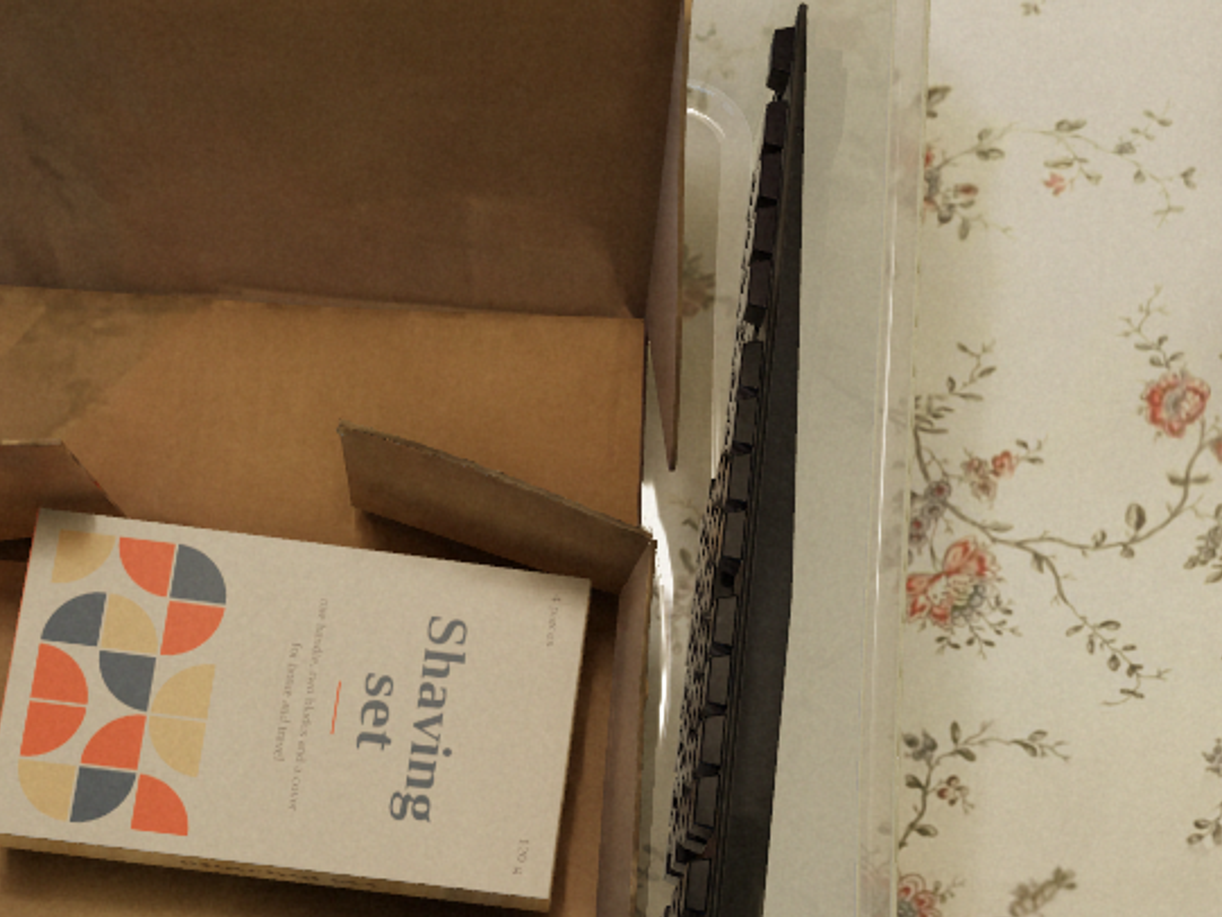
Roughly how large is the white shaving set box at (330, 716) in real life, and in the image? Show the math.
True span ≈ 18.6 cm
Opposite edges: (7, 675), (571, 747)
Span in the image = √((571 - 7)² + (747 - 675)²) = 569 px
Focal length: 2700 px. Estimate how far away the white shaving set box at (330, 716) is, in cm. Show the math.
Depth = focal length · true span / span in the image = 2700 · 18.6 / 569 = 88.3 cm
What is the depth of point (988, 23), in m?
1.013
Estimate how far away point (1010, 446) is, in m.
0.968
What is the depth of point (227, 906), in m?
0.918
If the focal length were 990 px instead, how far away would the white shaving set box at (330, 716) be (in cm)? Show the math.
Depth = focal length · true span / span in the image = 990 · 18.6 / 569 = 32.4 cm
